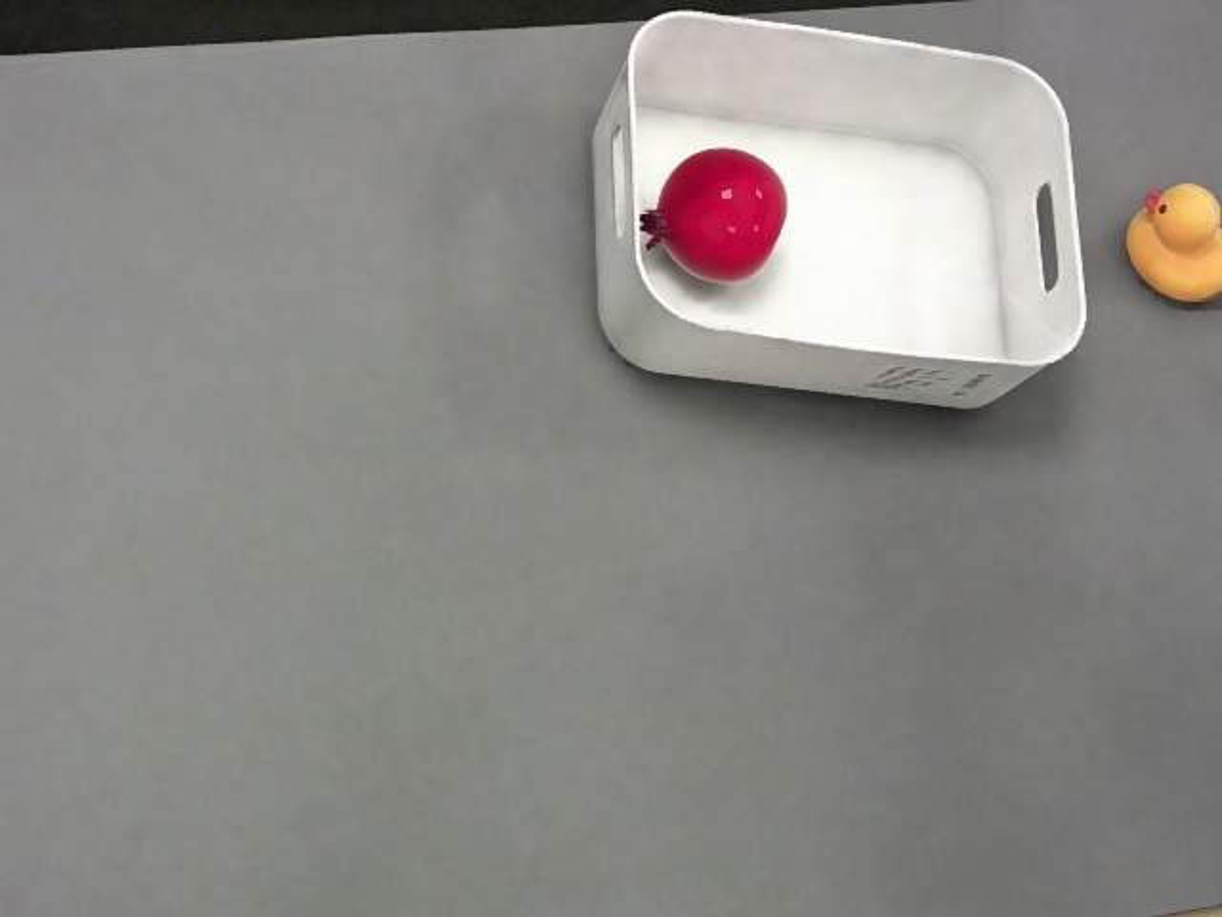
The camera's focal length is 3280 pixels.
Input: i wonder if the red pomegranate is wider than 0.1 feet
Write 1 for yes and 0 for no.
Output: 1
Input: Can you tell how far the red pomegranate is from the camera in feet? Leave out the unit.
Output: 6.1
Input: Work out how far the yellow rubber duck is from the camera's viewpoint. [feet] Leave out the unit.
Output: 6.5
